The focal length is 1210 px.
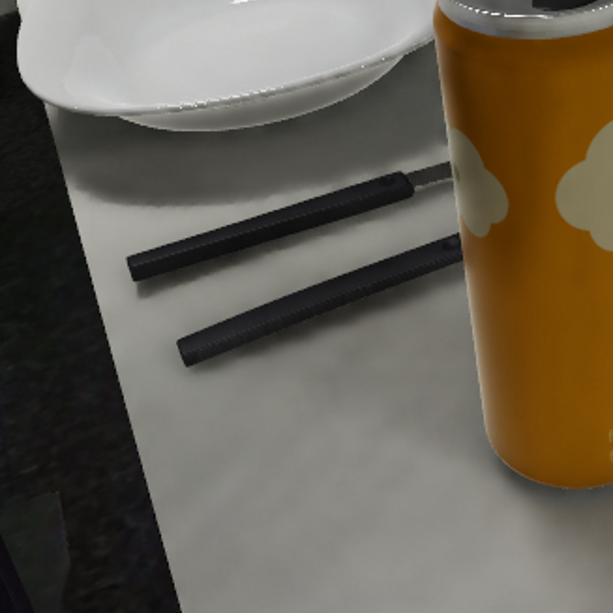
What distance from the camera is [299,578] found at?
1.163 ft

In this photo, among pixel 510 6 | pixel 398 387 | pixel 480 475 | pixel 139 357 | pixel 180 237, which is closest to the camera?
pixel 510 6

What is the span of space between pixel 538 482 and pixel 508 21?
15.2cm

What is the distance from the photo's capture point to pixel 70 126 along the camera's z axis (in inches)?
22.83

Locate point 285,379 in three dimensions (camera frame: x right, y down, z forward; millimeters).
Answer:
(-6, 24, 418)

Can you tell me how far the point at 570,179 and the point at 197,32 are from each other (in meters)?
0.378

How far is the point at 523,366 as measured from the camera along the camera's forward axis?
0.328 meters

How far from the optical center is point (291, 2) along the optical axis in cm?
63.4

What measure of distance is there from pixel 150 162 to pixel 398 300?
0.518ft

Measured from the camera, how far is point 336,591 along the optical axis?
13.72 inches

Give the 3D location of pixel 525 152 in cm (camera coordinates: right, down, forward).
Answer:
(5.2, -3.6, 28.1)

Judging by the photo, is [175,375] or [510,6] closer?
[510,6]

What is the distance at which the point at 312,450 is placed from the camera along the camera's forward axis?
0.391 m

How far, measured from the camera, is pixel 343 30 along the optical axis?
598 millimetres

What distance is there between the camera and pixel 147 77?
594 millimetres

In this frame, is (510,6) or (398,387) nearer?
(510,6)

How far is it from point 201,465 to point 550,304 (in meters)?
0.137
